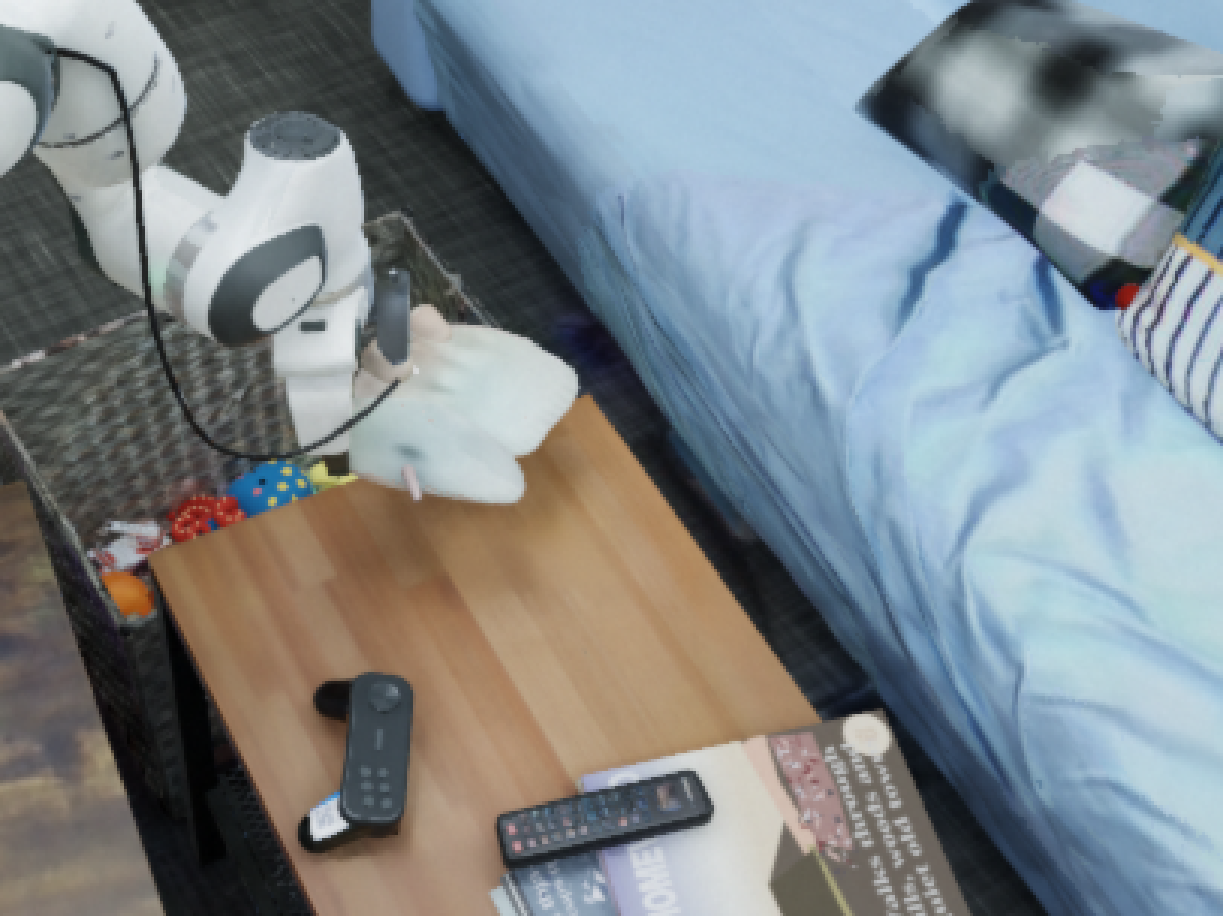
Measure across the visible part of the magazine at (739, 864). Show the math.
True size: about 26.5 cm
Edge pixels: (611, 894), (930, 821)
Apparent size = sqrt((930 - 611)^2 + (894 - 821)^2) = 327 px
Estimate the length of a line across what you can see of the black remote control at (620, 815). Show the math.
True size: about 17.2 cm
Edge pixels: (497, 844), (707, 795)
Apparent size = sqrt((707 - 497)^2 + (844 - 795)^2) = 216 px
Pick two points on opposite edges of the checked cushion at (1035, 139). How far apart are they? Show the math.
True size: about 24.6 cm
Edge pixels: (989, 210), (1119, 15)
Apparent size = sqrt((1119 - 989)^2 + (210 - 15)^2) = 234 px
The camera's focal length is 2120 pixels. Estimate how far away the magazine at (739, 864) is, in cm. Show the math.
Depth = focal length * true size / apparent size = 2120 * 26.5 / 327 = 171.8 cm
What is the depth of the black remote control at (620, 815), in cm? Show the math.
Depth = focal length * true size / apparent size = 2120 * 17.2 / 216 = 168.8 cm
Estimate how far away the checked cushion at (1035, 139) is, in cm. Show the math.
Depth = focal length * true size / apparent size = 2120 * 24.6 / 234 = 222.9 cm
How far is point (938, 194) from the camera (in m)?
2.347
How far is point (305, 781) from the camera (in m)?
1.726
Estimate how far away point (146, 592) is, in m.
2.364
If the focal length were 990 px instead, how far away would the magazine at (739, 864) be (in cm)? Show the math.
Depth = focal length * true size / apparent size = 990 * 26.5 / 327 = 80.2 cm
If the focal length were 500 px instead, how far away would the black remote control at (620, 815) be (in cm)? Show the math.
Depth = focal length * true size / apparent size = 500 * 17.2 / 216 = 39.8 cm
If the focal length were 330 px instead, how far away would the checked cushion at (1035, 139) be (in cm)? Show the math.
Depth = focal length * true size / apparent size = 330 * 24.6 / 234 = 34.7 cm
